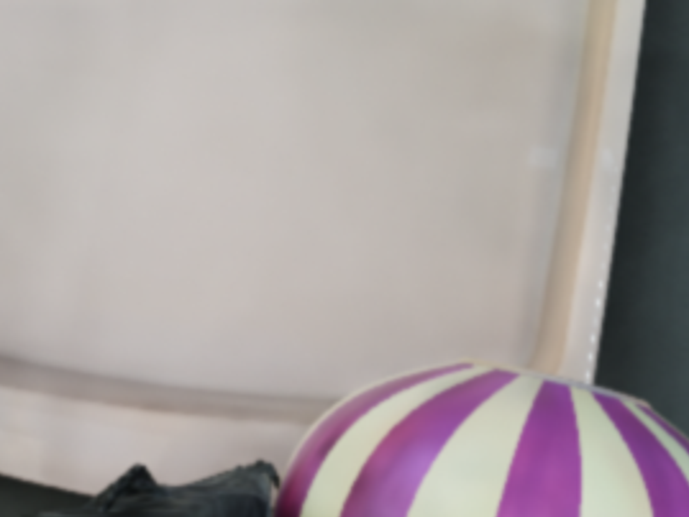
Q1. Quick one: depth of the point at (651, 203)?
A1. about 179 mm

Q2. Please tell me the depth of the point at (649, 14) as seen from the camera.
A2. about 186 mm

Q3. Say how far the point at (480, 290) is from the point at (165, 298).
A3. about 56 mm

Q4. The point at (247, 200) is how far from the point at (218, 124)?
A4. about 15 mm

